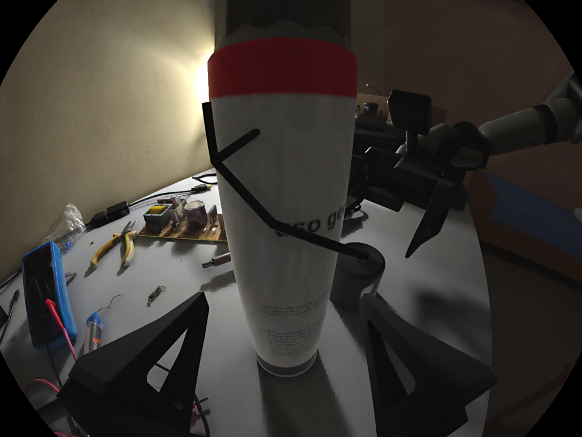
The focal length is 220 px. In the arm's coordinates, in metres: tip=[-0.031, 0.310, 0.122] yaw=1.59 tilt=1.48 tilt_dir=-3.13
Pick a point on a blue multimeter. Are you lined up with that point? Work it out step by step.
Blue multimeter: at (50, 273)
Going straight down, the gripper lands at: (285, 363)
Offset right in the picture ≈ -0.275 m
Offset up in the picture ≈ 0.015 m
Picture right, in the arm's axes = (cos(yaw), sin(yaw)) = (cos(1.59), sin(1.59)) = (-0.019, 1.000)
Picture up, in the arm's axes = (-sin(yaw), cos(yaw)) = (-1.000, -0.019)
Move = offset right × picture right + offset up × picture up = -0.275 × (-0.019, 1.000) + 0.015 × (-1.000, -0.019) = (-0.010, -0.275) m
Goal = tip + move = (-0.031, 0.310) + (-0.010, -0.275) = (-0.041, 0.035) m
Distance to move = √((-0.010)² + (-0.275)²) = 0.275 m
Lined up (within 0.02 m)? 0.275 ≥ 0.02, so no
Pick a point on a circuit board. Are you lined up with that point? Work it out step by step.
Circuit board: at (162, 221)
Going straight down, the gripper lands at: (285, 363)
Offset right in the picture ≈ -0.201 m
Offset up in the picture ≈ 0.193 m
Picture right, in the arm's axes = (cos(yaw), sin(yaw)) = (cos(1.59), sin(1.59)) = (-0.019, 1.000)
Picture up, in the arm's axes = (-sin(yaw), cos(yaw)) = (-1.000, -0.019)
Move = offset right × picture right + offset up × picture up = -0.201 × (-0.019, 1.000) + 0.193 × (-1.000, -0.019) = (-0.189, -0.205) m
Goal = tip + move = (-0.031, 0.310) + (-0.189, -0.205) = (-0.220, 0.105) m
Distance to move = √((-0.189)² + (-0.205)²) = 0.279 m
Lined up (within 0.02 m)? 0.279 ≥ 0.02, so no
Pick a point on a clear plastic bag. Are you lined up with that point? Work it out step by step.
Clear plastic bag: at (71, 229)
Going straight down, the gripper lands at: (285, 363)
Offset right in the picture ≈ -0.400 m
Offset up in the picture ≈ 0.143 m
Picture right, in the arm's axes = (cos(yaw), sin(yaw)) = (cos(1.59), sin(1.59)) = (-0.019, 1.000)
Picture up, in the arm's axes = (-sin(yaw), cos(yaw)) = (-1.000, -0.019)
Move = offset right × picture right + offset up × picture up = -0.400 × (-0.019, 1.000) + 0.143 × (-1.000, -0.019) = (-0.135, -0.403) m
Goal = tip + move = (-0.031, 0.310) + (-0.135, -0.403) = (-0.166, -0.093) m
Distance to move = √((-0.135)² + (-0.403)²) = 0.425 m
Lined up (within 0.02 m)? 0.425 ≥ 0.02, so no
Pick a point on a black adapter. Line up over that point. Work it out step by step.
Black adapter: at (117, 210)
Going straight down, the gripper lands at: (285, 363)
Offset right in the picture ≈ -0.345 m
Offset up in the picture ≈ 0.237 m
Picture right, in the arm's axes = (cos(yaw), sin(yaw)) = (cos(1.59), sin(1.59)) = (-0.019, 1.000)
Picture up, in the arm's axes = (-sin(yaw), cos(yaw)) = (-1.000, -0.019)
Move = offset right × picture right + offset up × picture up = -0.345 × (-0.019, 1.000) + 0.237 × (-1.000, -0.019) = (-0.230, -0.350) m
Goal = tip + move = (-0.031, 0.310) + (-0.230, -0.350) = (-0.261, -0.040) m
Distance to move = √((-0.230)² + (-0.350)²) = 0.419 m
Lined up before the move (within 0.02 m)? 0.419 ≥ 0.02, so no
